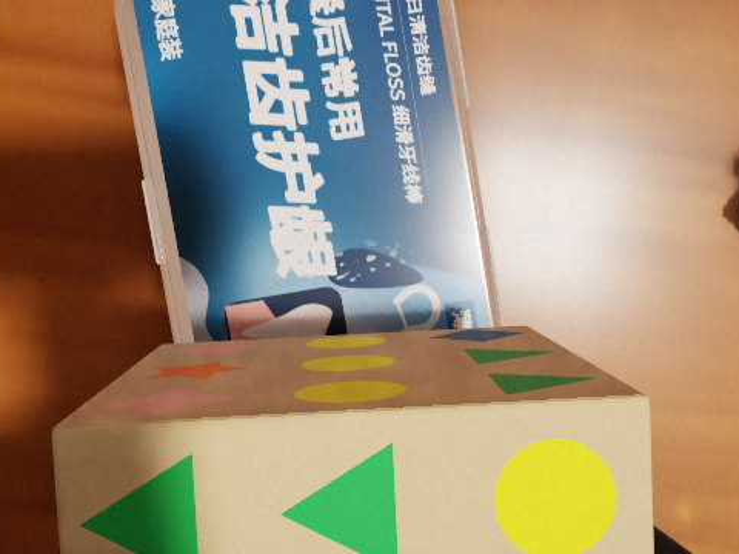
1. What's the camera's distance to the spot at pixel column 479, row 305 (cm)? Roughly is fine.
The spot at pixel column 479, row 305 sits about 17 cm away.
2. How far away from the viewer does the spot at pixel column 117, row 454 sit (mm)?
Roughly 86 mm.
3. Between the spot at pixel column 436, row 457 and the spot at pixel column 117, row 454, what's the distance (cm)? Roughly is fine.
Around 3 cm, point to point.
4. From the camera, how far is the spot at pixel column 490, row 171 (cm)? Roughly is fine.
Approximately 20 cm.
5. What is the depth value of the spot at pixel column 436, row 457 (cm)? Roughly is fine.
Around 9 cm.
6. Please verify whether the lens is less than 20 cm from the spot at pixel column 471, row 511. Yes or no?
Yes
